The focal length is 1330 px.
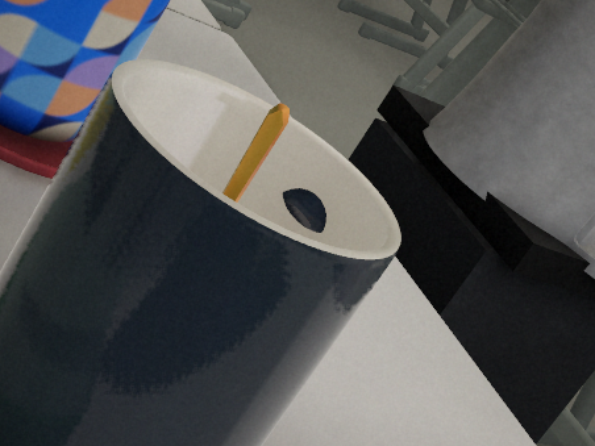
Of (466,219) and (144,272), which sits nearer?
(144,272)

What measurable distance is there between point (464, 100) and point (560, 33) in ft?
0.235

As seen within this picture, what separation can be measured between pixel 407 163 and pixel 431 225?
48mm

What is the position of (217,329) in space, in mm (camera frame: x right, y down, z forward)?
(-17, 23, 285)

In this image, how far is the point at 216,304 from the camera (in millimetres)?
283

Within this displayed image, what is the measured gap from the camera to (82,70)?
48.4cm

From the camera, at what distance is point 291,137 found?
1.133 feet

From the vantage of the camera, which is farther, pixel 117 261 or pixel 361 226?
pixel 361 226

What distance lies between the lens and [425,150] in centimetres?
78.7

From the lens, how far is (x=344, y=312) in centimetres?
30.1

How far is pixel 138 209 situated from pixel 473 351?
0.502 m

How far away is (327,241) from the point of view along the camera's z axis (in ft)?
1.118

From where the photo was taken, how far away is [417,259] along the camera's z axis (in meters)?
0.754

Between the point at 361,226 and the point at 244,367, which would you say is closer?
the point at 244,367

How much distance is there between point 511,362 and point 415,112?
16.0 centimetres

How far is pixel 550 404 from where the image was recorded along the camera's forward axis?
0.817m

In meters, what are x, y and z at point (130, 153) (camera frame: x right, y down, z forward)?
(-0.035, -0.015, 0.282)
